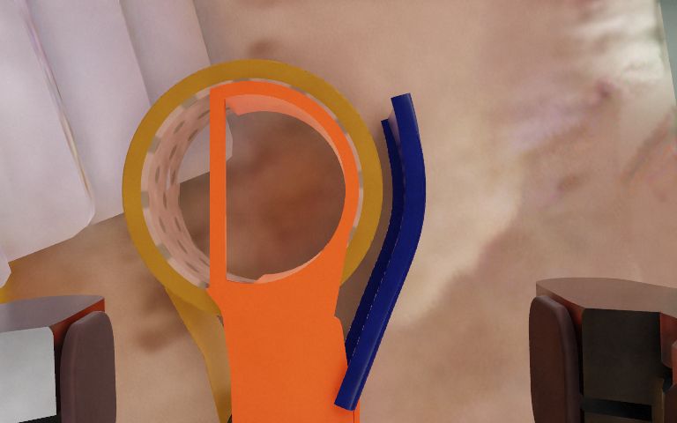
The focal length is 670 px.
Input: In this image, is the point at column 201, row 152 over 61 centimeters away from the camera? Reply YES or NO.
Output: NO
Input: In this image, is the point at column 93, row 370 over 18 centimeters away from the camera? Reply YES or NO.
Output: NO
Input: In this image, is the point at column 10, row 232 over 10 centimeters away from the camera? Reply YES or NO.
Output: YES
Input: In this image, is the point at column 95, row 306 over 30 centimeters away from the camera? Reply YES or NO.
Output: NO
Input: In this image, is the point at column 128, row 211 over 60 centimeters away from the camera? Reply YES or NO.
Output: NO
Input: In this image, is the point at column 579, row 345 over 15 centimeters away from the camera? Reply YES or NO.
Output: NO
